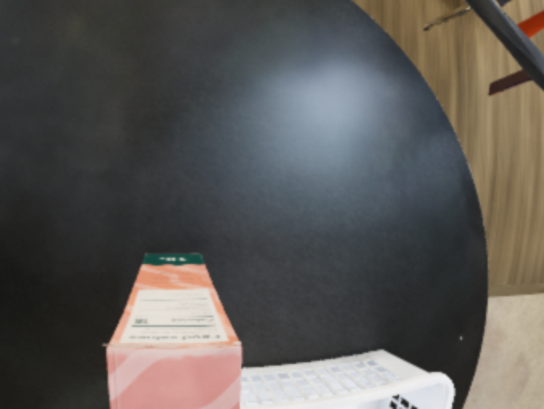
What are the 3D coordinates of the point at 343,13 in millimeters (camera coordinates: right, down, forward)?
(90, -211, 428)

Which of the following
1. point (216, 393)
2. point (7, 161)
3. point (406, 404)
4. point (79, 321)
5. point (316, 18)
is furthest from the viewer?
point (406, 404)

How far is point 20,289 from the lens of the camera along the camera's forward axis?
1.192ft

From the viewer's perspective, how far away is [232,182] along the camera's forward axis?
1.339 ft

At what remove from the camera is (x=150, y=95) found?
38.3 cm

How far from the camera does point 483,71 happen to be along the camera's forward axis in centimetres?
138.9

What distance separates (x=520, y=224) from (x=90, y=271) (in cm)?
161.5

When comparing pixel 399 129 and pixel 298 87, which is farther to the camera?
pixel 399 129

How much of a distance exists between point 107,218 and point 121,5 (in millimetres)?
224

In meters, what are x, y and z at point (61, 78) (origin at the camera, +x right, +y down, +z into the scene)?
(-0.211, -0.126, 0.360)

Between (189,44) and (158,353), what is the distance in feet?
1.150

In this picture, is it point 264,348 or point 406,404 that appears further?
point 406,404

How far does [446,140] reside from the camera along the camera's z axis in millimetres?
467

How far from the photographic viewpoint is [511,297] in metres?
1.476

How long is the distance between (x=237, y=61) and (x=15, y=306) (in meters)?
0.351

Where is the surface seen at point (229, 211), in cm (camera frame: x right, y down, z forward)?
(-4.2, 0.7, 40.9)

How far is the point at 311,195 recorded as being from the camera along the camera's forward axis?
429 millimetres

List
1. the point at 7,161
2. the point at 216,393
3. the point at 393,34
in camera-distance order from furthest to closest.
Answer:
the point at 393,34 > the point at 7,161 > the point at 216,393

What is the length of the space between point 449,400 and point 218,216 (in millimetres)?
304

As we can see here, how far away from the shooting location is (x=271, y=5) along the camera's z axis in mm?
408

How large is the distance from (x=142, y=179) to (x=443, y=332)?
41.0 centimetres

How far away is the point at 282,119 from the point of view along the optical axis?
417 mm

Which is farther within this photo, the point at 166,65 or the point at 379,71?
the point at 379,71
